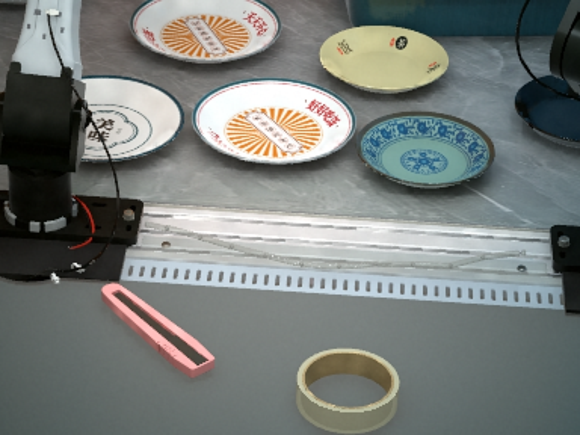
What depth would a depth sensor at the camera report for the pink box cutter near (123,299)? ~1.82 m
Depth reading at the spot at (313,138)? ~2.08 m
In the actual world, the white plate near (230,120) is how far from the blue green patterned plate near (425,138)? ~0.21 m
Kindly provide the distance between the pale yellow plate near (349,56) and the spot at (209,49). ~0.16 m
